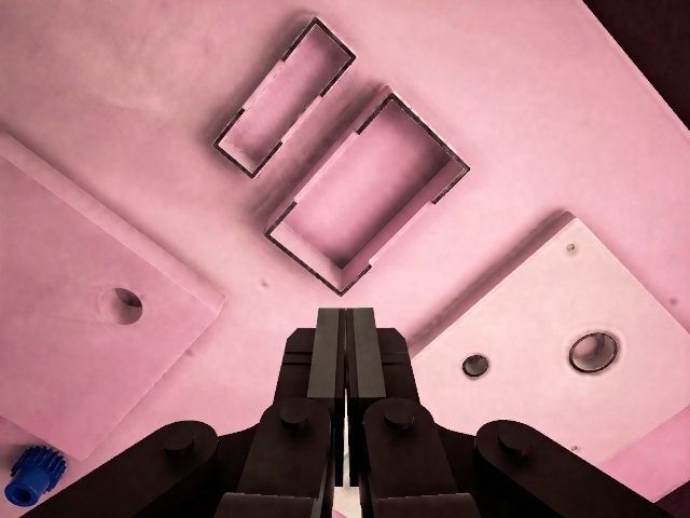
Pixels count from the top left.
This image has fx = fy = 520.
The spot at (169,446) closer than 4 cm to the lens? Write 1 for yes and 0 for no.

0

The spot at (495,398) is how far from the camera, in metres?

0.227 m

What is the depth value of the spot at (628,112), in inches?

7.3 in

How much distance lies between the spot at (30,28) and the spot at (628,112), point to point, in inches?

8.3 in

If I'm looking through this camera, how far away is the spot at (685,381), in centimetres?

22.3 cm

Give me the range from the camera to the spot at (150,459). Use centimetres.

8.0 cm

